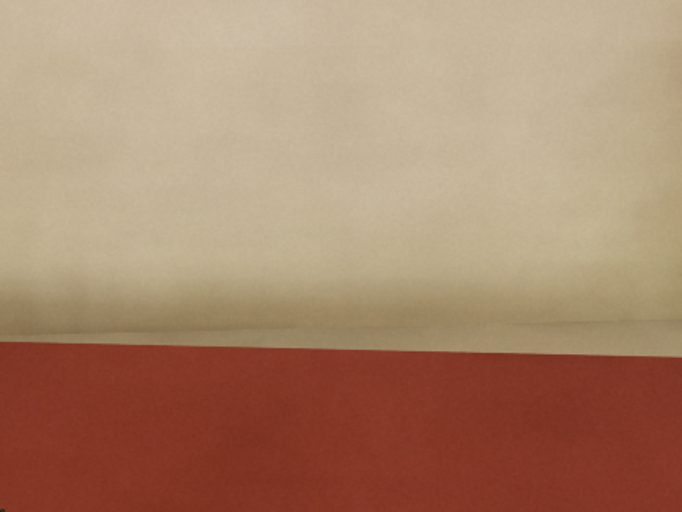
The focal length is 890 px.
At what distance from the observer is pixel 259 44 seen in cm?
22.6

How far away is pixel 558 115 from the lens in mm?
247

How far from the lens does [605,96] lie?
245 mm

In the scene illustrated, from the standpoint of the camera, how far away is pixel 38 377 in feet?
0.677

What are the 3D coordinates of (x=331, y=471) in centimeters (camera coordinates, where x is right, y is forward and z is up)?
(-0.2, 18.6, -4.6)

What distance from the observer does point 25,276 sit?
10.01 inches

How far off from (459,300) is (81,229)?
115 millimetres

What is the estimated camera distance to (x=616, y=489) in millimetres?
187

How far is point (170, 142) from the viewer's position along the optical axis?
0.779 ft

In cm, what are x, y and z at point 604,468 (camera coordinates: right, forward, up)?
(5.5, 19.2, -4.5)

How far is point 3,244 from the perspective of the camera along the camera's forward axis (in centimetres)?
24.8

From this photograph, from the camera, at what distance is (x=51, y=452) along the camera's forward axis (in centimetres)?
18.6

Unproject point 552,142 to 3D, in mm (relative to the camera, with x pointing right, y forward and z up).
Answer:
(57, 251, 31)
